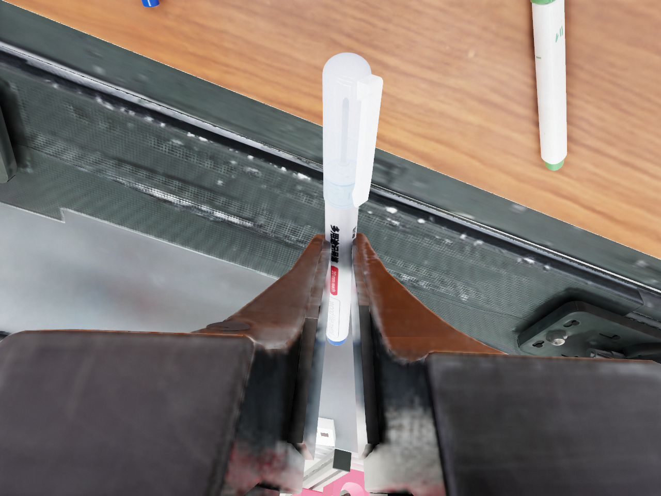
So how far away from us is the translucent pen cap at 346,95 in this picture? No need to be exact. 9 cm
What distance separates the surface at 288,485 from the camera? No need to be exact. 7 cm
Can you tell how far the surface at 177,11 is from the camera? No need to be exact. 20 cm
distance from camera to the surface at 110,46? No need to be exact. 24 cm
